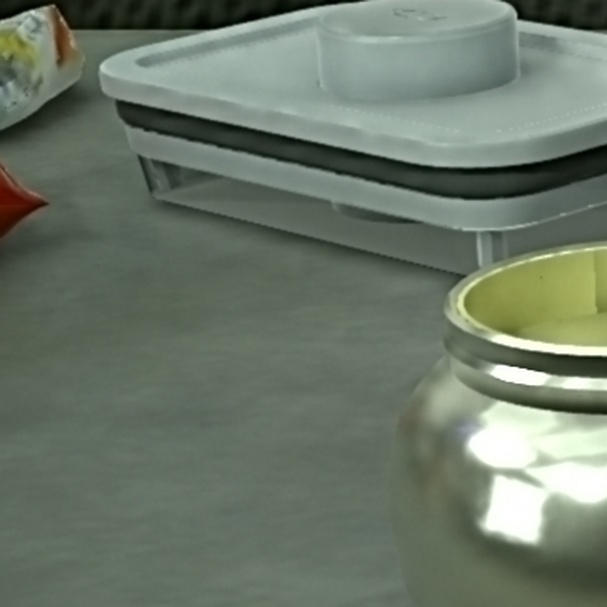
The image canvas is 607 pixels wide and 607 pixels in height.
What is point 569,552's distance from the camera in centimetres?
51.7

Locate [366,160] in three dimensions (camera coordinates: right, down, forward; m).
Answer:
(0.015, -0.033, 0.777)

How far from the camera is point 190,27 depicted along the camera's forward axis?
120.6 centimetres

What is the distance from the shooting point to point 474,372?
0.54 m

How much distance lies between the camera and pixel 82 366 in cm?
73.0

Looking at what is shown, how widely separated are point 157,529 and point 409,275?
0.558ft

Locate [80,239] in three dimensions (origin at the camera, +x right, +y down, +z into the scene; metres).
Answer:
(-0.055, -0.016, 0.833)

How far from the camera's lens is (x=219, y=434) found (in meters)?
0.68

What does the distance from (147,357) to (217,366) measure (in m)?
0.02

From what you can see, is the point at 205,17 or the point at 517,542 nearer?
the point at 517,542

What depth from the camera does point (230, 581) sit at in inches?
23.56

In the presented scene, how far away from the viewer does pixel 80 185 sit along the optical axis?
0.89 meters

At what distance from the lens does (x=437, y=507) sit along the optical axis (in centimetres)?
53.3

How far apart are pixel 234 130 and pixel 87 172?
0.10 m

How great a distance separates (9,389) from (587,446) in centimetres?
22.6

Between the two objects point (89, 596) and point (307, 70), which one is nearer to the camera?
point (89, 596)

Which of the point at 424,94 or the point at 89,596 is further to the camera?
the point at 424,94

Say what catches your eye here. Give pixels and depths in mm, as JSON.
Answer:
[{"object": "white lid", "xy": [411, 142], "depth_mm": 757}]
